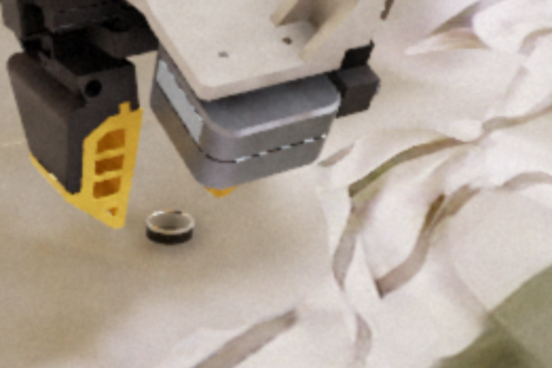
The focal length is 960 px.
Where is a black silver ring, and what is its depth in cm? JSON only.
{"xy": [170, 221], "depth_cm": 42.5}
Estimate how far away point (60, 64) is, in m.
0.308
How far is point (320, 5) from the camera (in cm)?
26.2
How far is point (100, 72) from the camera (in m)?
0.300
